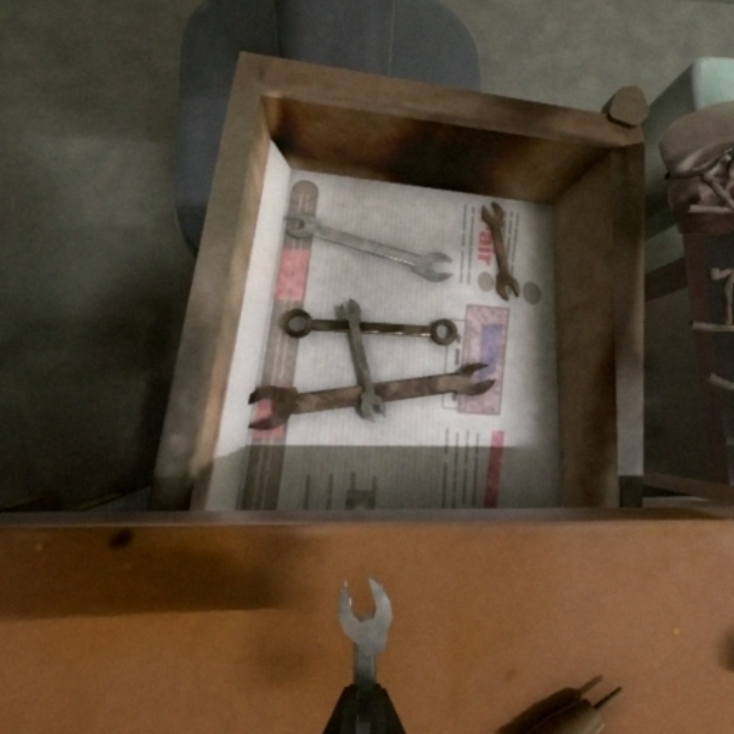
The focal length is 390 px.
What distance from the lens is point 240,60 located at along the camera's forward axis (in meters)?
0.25

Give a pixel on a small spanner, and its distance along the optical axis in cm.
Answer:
(364, 677), 11.1 cm

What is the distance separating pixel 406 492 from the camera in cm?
28.4

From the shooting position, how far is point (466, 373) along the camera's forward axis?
296 millimetres

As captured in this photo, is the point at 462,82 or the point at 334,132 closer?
the point at 334,132

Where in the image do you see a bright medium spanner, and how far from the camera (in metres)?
(420,270), 0.307 metres

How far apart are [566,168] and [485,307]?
0.11 metres

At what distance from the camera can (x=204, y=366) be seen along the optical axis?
0.22 meters

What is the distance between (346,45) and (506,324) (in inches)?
19.60

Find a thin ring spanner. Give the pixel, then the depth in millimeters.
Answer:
(425, 331), 299 millimeters

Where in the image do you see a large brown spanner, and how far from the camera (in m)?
(294,403), 0.283 m

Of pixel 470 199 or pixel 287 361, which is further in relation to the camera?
pixel 470 199

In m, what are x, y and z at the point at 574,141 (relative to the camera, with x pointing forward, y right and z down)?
(0.259, 0.136, -0.148)

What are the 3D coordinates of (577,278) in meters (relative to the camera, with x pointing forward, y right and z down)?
(0.288, 0.154, -0.065)

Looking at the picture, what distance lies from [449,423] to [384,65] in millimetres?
563

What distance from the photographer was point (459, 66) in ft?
2.40

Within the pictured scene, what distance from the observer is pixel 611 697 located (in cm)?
15.6

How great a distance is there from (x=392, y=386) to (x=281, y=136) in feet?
0.64

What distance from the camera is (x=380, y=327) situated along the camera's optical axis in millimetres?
297

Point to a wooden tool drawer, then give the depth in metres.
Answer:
(349, 125), 0.264 metres

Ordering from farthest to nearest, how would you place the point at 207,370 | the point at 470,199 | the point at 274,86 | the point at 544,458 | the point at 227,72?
the point at 227,72, the point at 470,199, the point at 544,458, the point at 274,86, the point at 207,370

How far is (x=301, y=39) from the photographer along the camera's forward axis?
542mm
